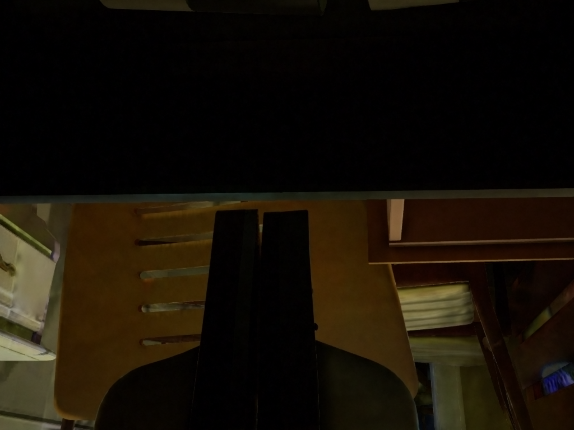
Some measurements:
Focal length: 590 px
Q1. is the spot at pixel <535, 220> more distant from the lens than the spot at pixel <182, 389>
Options: Yes | No
A1. Yes

Q2. Is it the spot at pixel <294, 107> or the spot at pixel <389, 392> that's farther from the camera?
Options: the spot at pixel <389, 392> | the spot at pixel <294, 107>
A2. the spot at pixel <294, 107>

Q3. Which is closer: the spot at pixel <462, 221>, the spot at pixel <138, 420>?
Options: the spot at pixel <462, 221> | the spot at pixel <138, 420>
A3. the spot at pixel <138, 420>

